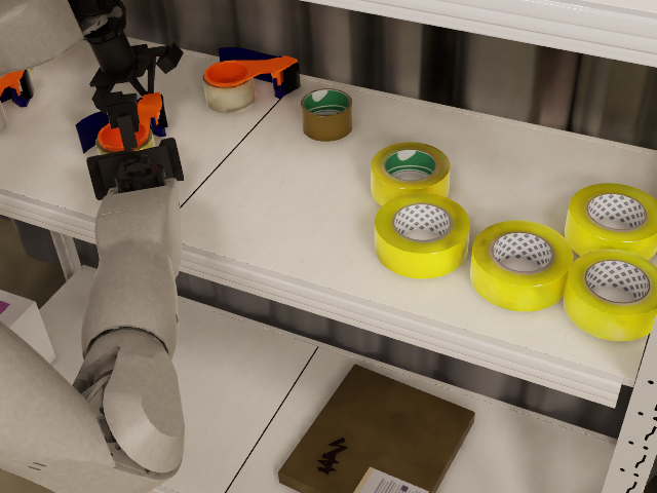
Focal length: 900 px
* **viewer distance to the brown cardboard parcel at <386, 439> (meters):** 1.9
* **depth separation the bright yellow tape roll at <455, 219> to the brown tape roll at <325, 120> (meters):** 0.2
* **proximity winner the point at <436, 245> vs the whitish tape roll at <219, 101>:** point at <436, 245>
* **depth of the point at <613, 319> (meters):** 1.1
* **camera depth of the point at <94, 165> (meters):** 1.3
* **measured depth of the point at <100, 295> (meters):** 1.0
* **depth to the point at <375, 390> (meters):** 2.0
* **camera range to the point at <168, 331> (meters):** 1.0
